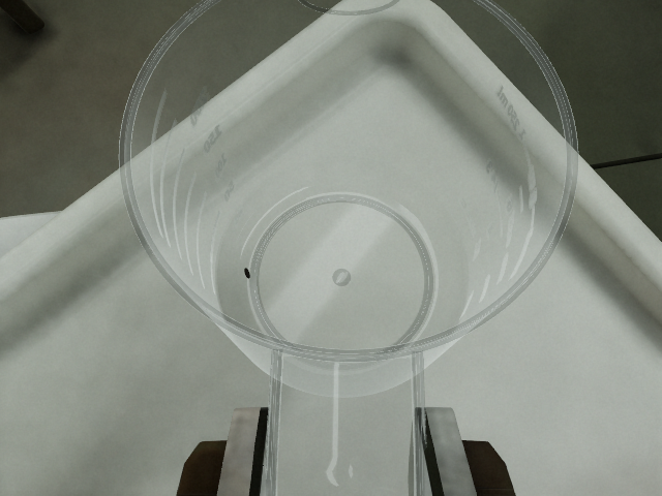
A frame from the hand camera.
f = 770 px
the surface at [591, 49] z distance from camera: 116.0cm
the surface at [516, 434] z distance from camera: 29.0cm
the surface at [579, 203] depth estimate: 28.9cm
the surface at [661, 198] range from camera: 110.7cm
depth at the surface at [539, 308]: 30.2cm
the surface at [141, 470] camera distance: 27.8cm
